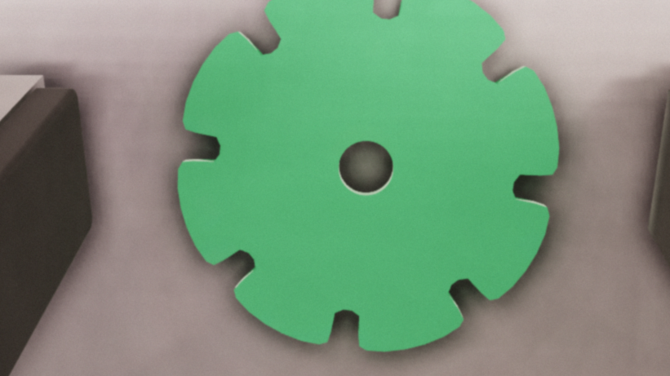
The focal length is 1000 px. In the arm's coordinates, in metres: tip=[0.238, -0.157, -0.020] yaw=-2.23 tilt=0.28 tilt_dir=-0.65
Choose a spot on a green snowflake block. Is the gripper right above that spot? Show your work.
Green snowflake block: pixel (471, 157)
Spot straight below the gripper: (366, 146)
Gap right in the picture ≈ 0.008 m
Gap up in the picture ≈ -0.001 m
Picture right, in the arm's axes = (cos(yaw), sin(yaw)) = (cos(-2.23), sin(-2.23)) = (-0.612, -0.790)
Picture up, in the arm's axes = (-sin(yaw), cos(yaw)) = (0.790, -0.612)
Move = gap right × picture right + gap up × picture up = 0.008 × (-0.612, -0.790) + (-0.001) × (0.790, -0.612) = (-0.006, -0.006) m
Target = tip + move = (0.238, -0.157) + (-0.006, -0.006) = (0.232, -0.163) m
Distance to move = √((-0.006)² + (-0.006)²) = 0.008 m
Lined up (within 0.02 m)? 0.008 < 0.02, so yes
